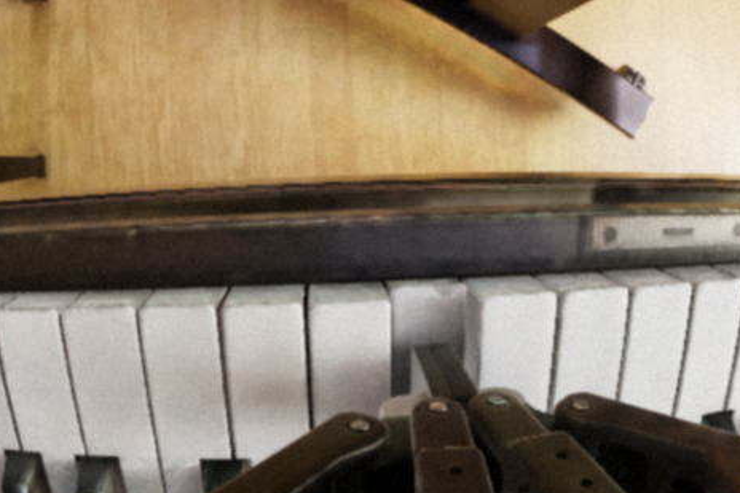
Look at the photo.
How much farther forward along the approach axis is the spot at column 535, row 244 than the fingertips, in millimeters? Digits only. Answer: 10
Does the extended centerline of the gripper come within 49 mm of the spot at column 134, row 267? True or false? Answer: False.
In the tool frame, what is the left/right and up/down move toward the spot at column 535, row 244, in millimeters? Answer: right: 34, up: 37
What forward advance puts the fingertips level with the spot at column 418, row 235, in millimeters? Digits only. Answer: 11
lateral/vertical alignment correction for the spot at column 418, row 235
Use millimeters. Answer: left: 3, up: 40
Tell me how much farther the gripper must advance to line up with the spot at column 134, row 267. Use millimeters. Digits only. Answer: 11
